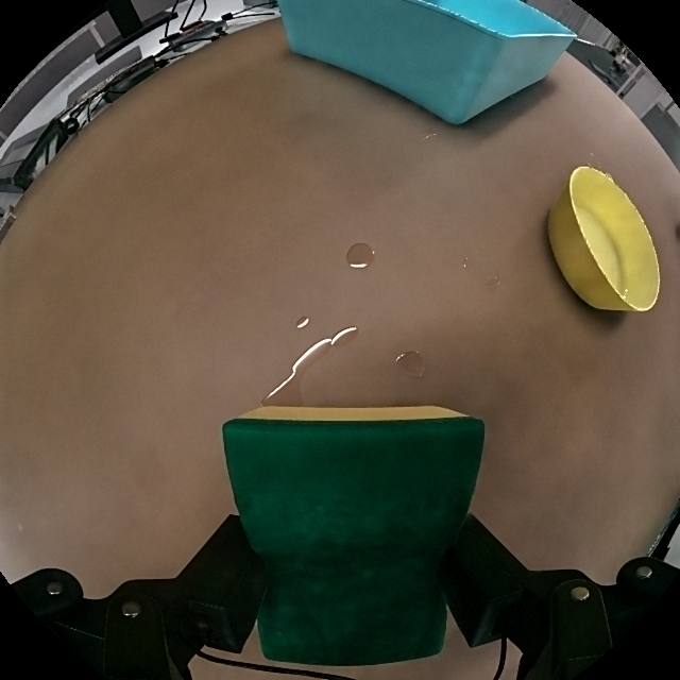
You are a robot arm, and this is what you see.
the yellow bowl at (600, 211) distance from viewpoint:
16.1 centimeters
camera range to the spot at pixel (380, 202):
17.2 centimeters
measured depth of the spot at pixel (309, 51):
19.0 centimeters
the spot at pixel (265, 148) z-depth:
17.9 centimeters
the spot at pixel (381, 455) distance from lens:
6.4 centimeters
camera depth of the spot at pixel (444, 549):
6.3 centimeters
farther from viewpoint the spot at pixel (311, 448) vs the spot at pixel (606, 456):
The spot at pixel (606, 456)
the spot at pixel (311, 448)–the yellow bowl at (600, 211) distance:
30.0 centimeters
